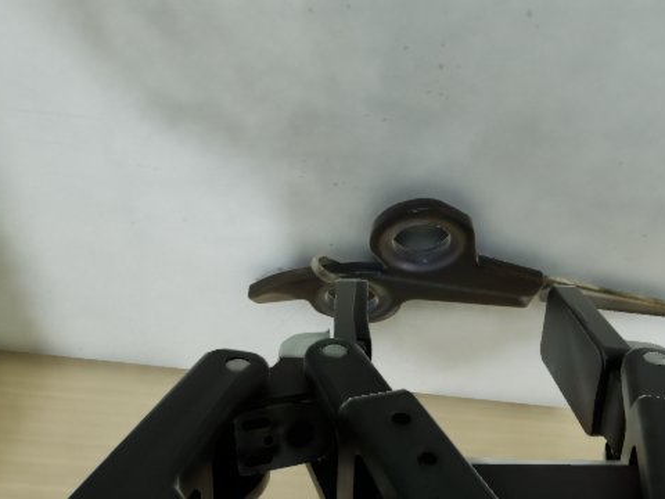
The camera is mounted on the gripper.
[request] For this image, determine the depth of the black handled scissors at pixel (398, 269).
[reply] 7.3 inches
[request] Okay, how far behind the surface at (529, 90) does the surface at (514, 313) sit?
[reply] 2.9 inches
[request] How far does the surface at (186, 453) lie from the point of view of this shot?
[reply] 3.6 inches
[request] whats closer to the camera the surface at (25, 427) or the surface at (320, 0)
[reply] the surface at (320, 0)
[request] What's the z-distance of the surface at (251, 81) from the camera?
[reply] 5.7 inches
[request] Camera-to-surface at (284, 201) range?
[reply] 6.9 inches
